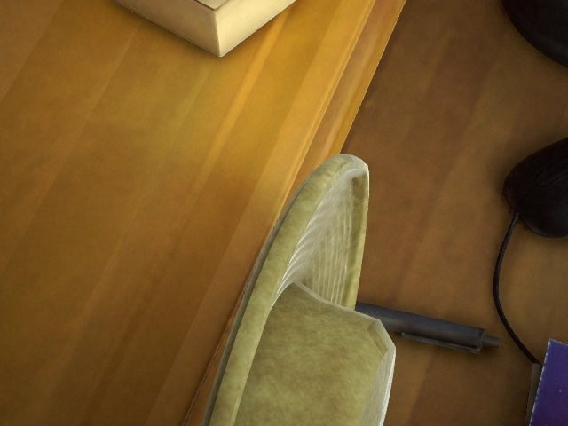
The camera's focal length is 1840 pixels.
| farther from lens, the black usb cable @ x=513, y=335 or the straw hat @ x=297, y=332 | black usb cable |
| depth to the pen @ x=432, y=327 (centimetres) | 103.1 |
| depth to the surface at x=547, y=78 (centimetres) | 117.0 |
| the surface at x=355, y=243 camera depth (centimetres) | 53.5 |
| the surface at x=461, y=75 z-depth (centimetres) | 117.2 |
